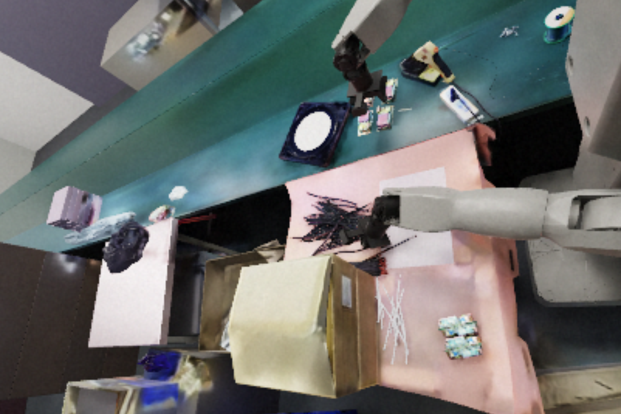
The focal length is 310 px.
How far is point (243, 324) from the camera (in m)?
0.824
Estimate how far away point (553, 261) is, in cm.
112.9
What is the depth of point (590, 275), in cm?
106.3
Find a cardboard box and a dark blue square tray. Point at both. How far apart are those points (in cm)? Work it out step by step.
Cardboard box: pixel (267, 323), depth: about 78.3 cm
Dark blue square tray: pixel (304, 138), depth: about 123.1 cm
Difference in the image plane: about 63.1 cm
Depth difference = 123.1 - 78.3 = 44.8 cm
Distance = sqrt(difference in the image plane^2 + depth difference^2) = sqrt(63.1^2 + 44.8^2) = 77.4 cm
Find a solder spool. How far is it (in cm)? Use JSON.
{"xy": [562, 27], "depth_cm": 79.5}
